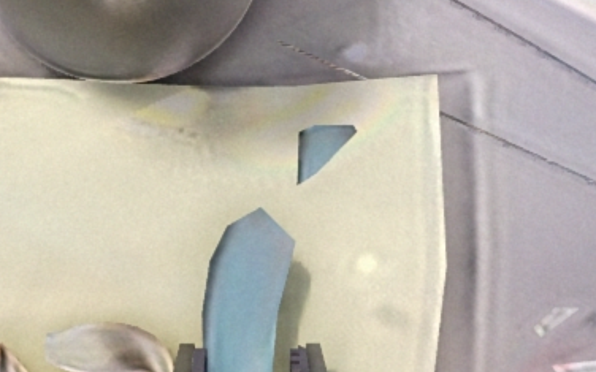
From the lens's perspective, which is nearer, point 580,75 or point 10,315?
point 10,315

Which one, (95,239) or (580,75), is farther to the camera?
(580,75)

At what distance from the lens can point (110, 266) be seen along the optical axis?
253 millimetres

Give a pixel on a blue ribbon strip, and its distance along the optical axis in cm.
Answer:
(246, 326), 22.0 cm

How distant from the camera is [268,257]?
22.4 cm

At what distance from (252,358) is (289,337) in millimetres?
33

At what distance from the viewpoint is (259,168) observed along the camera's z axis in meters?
0.263

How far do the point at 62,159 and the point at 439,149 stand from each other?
0.108m

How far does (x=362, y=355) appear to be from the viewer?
24.9 cm

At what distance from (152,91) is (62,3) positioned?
56 mm

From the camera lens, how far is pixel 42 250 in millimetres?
253

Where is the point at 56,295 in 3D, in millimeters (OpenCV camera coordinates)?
(-68, 31, 251)

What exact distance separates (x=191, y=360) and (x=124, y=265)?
55mm

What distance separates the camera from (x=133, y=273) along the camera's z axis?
25.3 cm

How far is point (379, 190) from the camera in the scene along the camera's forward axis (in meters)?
0.260

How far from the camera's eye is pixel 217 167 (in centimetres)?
26.2

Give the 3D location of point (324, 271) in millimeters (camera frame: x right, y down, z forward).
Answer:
(7, 24, 255)
